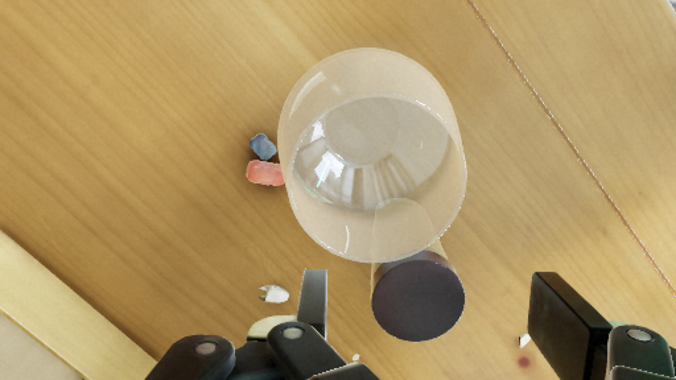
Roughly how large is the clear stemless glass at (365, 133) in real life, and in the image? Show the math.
True size ≈ 9.8 cm
Endpoints: (345, 50), (397, 259)
Size in the image = √((397 - 345)² + (259 - 50)²) = 215 px
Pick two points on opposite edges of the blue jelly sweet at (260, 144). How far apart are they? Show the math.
True size ≈ 1.5 cm
Endpoints: (254, 137), (271, 156)
Size in the image = √((271 - 254)² + (156 - 137)²) = 25 px
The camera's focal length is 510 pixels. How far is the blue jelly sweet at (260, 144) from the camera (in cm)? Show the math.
Distance = focal length × true size / size in the image = 510 × 1.5 / 25 = 30.6 cm
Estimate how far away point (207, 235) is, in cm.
32.0
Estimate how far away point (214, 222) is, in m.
0.317
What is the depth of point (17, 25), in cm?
27.8
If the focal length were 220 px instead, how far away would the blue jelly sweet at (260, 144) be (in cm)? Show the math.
Distance = focal length × true size / size in the image = 220 × 1.5 / 25 = 13.2 cm
